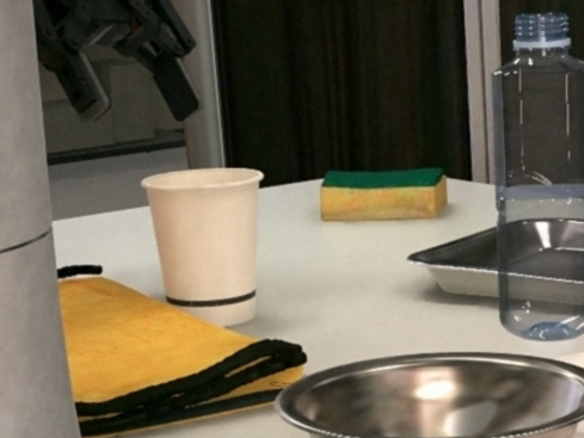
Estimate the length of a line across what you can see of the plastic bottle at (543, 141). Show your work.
Physical size ≈ 18.1 cm
Edges: (540, 13), (549, 341)
Size in pixels = √((549 - 540)² + (341 - 13)²) = 328 px
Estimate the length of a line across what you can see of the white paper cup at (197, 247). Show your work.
Physical size ≈ 6.0 cm
Edges: (157, 247), (256, 247)
Size in pixels = 256 - 157 = 99 px
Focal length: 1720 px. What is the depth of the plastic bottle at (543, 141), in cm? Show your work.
Distance = focal length · physical size / size in pixels = 1720 · 18.1 / 328 = 94.9 cm
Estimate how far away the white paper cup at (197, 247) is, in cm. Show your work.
Distance = focal length · physical size / size in pixels = 1720 · 6.0 / 99 = 104.2 cm
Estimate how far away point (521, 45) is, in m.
0.939
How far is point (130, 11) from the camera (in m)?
1.109
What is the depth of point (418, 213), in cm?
136.5
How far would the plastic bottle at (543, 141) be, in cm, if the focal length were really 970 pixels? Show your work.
Distance = focal length · physical size / size in pixels = 970 · 18.1 / 328 = 53.5 cm
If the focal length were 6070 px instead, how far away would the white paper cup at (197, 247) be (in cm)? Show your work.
Distance = focal length · physical size / size in pixels = 6070 · 6.0 / 99 = 367.9 cm
